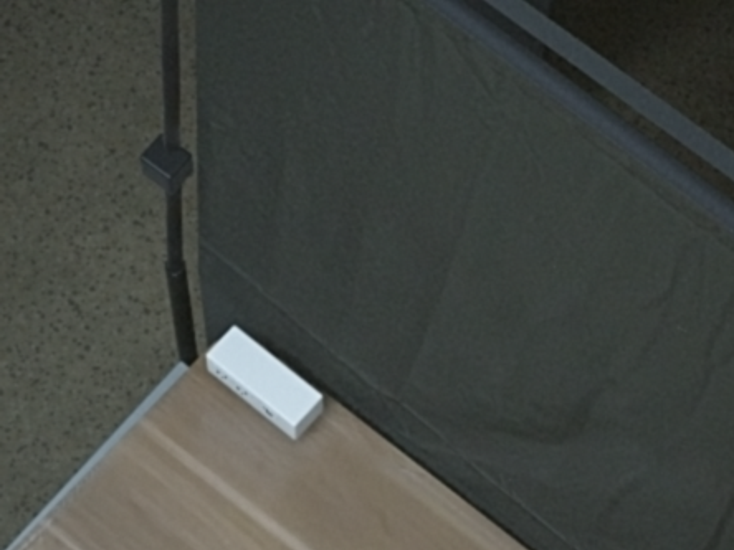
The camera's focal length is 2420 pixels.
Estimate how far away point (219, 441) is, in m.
2.787
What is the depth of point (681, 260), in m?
2.092
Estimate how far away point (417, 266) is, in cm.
245.4
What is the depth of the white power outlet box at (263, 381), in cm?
277.4
